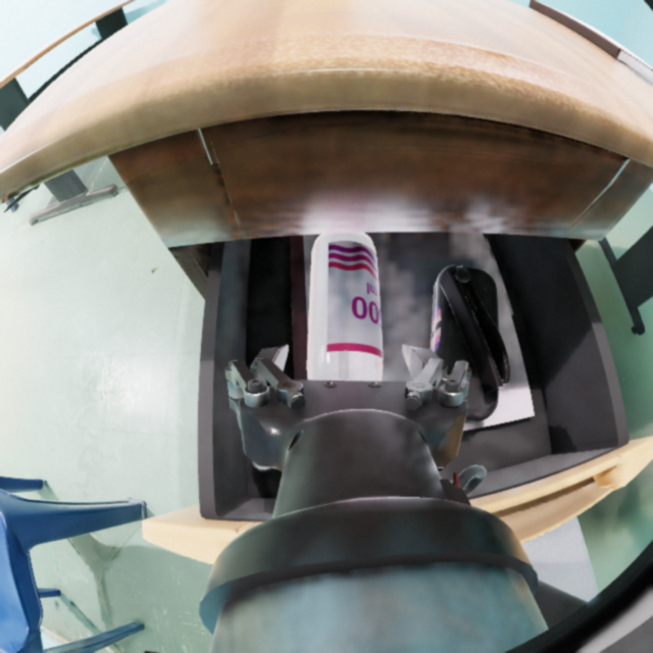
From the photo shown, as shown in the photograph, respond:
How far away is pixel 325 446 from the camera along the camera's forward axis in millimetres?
78

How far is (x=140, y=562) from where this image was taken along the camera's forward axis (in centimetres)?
57.8

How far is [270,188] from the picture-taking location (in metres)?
0.161

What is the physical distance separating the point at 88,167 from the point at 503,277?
74.14 inches

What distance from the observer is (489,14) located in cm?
16.0

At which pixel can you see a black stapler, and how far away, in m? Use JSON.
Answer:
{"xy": [462, 297], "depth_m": 0.249}

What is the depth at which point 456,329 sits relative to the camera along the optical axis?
0.264m

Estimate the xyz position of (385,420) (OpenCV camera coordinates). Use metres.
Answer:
(0.017, 0.027, 0.088)

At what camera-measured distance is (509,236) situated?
0.327m

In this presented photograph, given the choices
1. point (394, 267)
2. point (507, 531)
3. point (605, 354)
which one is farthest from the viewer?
point (394, 267)

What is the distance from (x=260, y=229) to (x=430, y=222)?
0.112m

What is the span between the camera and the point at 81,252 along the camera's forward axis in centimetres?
97.5

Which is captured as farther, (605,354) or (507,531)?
(605,354)

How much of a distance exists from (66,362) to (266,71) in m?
1.109

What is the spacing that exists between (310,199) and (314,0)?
0.552ft

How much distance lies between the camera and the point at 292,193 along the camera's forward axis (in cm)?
16.6

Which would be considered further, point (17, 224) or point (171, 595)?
point (17, 224)

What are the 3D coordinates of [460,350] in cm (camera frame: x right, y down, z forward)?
(11.5, 2.1, 25.6)
